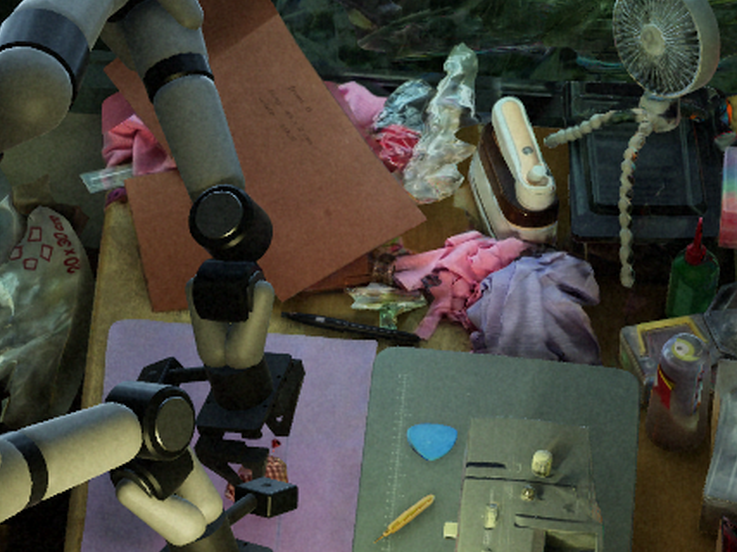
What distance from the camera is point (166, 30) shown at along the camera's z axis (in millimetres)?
4368

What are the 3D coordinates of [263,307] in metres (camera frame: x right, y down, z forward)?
(-0.096, 0.029, 4.299)

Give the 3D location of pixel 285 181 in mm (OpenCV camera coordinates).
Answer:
(-83, -94, 4697)

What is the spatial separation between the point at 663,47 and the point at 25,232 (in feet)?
2.406

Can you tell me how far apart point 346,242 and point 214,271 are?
15.32 inches

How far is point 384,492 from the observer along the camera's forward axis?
4.365 m

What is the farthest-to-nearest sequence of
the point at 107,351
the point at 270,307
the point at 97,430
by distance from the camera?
the point at 107,351
the point at 270,307
the point at 97,430

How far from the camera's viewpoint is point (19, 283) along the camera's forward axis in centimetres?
479.6

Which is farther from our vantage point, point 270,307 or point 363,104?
point 363,104

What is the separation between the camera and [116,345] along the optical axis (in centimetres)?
459.7

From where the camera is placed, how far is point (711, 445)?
14.870 ft

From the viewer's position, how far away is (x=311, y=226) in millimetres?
4675

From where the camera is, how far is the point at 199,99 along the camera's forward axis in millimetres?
4341

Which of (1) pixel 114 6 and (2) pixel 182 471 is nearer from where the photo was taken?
(2) pixel 182 471

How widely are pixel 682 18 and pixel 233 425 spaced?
61.7 cm

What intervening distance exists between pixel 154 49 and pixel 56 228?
0.569 meters

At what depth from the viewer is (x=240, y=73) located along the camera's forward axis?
15.630ft
